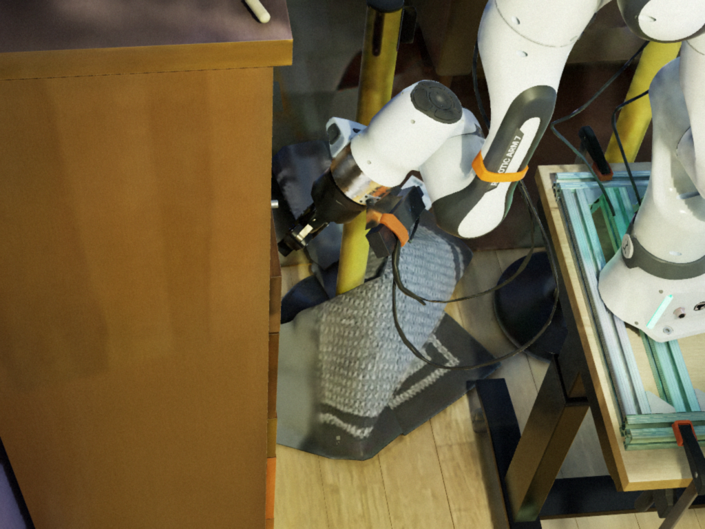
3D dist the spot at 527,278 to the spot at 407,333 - 1.5 feet
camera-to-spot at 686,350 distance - 5.3 feet
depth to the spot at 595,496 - 7.3 feet
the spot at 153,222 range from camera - 4.0 feet
